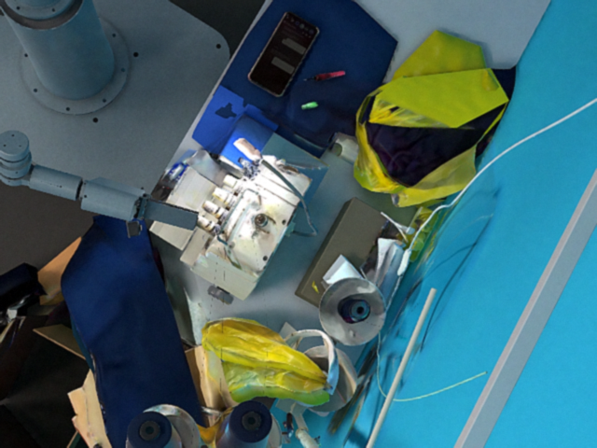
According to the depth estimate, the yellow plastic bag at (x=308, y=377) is 1.46 m from the camera.
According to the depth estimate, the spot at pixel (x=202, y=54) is 2.10 m from the camera.
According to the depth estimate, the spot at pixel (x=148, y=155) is 2.06 m from the camera.
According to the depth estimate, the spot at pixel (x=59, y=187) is 1.45 m from the camera.
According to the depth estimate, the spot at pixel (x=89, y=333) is 1.57 m from the camera.
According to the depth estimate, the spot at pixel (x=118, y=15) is 2.08 m from the camera.
